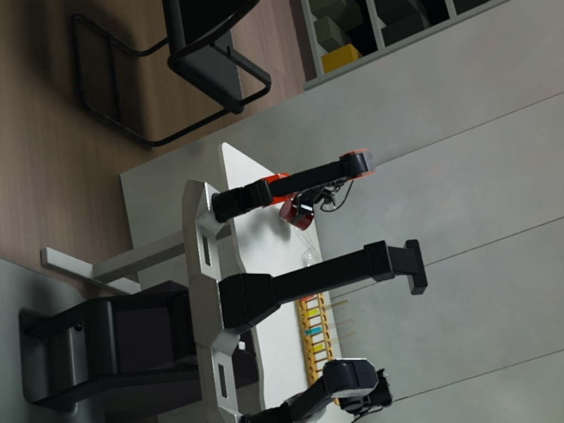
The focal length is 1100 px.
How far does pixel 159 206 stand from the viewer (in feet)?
13.672

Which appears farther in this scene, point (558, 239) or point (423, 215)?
point (423, 215)

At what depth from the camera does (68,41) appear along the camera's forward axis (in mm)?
4296

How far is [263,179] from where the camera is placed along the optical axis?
3080 millimetres

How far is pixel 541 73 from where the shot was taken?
3575 mm

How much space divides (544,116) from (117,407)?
64.80 inches

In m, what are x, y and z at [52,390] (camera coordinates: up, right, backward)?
(-0.510, -0.654, -3.133)

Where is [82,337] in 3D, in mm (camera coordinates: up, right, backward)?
(-368, -583, -3223)

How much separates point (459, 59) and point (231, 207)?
1.106m

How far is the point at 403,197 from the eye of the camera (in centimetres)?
369.3

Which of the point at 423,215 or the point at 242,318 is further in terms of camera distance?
the point at 423,215

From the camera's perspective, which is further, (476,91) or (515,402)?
(476,91)

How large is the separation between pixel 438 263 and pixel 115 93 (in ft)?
5.271

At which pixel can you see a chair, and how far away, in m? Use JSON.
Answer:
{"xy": [189, 32], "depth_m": 3.989}

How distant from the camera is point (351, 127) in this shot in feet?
12.669

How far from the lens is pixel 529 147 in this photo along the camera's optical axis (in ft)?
11.566

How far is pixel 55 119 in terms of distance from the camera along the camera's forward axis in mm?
4025

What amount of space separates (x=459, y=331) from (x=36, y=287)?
131.1cm
